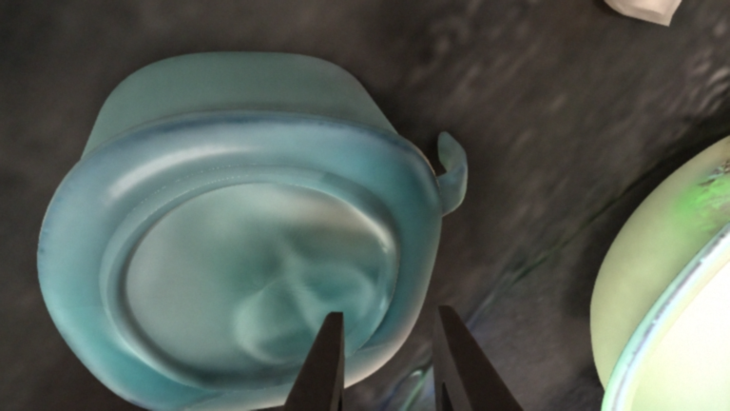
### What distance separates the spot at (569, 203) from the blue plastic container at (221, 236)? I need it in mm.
Close to 221 mm.

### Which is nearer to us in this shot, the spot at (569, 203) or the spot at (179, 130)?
The spot at (179, 130).

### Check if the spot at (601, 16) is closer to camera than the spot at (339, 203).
No.

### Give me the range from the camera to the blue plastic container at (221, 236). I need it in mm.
173 mm.

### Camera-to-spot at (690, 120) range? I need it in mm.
It's roughly 306 mm from the lens.

